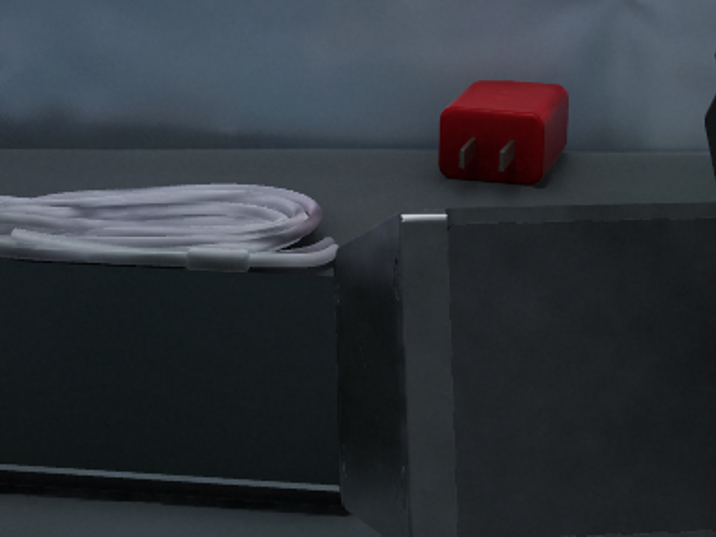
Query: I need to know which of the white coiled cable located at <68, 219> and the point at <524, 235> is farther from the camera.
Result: Looks like the white coiled cable located at <68, 219>.
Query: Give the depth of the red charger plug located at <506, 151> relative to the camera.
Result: I'd estimate 600 mm.
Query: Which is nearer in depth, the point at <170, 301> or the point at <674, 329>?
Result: The point at <674, 329> sits closer.
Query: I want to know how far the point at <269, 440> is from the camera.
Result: That's 403 mm.
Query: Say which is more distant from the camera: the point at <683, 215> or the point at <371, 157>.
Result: The farther one is the point at <371, 157>.
